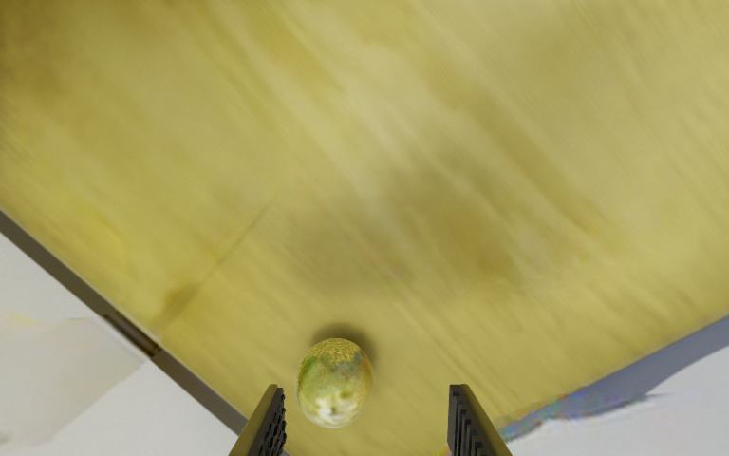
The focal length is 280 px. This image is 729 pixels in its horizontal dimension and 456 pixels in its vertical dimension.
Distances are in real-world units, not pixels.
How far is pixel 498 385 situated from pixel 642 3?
226 mm

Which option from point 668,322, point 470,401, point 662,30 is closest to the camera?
point 470,401

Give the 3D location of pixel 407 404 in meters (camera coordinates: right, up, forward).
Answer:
(0.033, -0.134, 0.211)

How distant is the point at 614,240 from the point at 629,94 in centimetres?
7.7

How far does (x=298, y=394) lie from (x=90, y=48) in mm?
239

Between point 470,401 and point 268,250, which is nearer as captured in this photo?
point 470,401

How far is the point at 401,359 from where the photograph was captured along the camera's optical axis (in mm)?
200

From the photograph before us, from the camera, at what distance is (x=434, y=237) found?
6.71 inches

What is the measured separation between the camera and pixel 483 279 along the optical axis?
0.174 m

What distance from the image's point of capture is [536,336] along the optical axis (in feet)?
0.593

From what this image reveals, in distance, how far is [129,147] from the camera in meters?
0.179

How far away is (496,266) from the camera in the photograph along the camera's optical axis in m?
0.170

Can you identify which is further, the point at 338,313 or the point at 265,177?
the point at 338,313

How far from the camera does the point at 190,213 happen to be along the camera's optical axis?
0.187 metres

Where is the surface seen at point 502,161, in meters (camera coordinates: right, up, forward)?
(0.076, 0.036, 0.153)

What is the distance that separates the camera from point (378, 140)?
0.519 ft

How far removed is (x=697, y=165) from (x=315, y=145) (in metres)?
0.201

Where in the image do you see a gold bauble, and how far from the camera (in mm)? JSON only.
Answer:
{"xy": [320, 384], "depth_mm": 158}
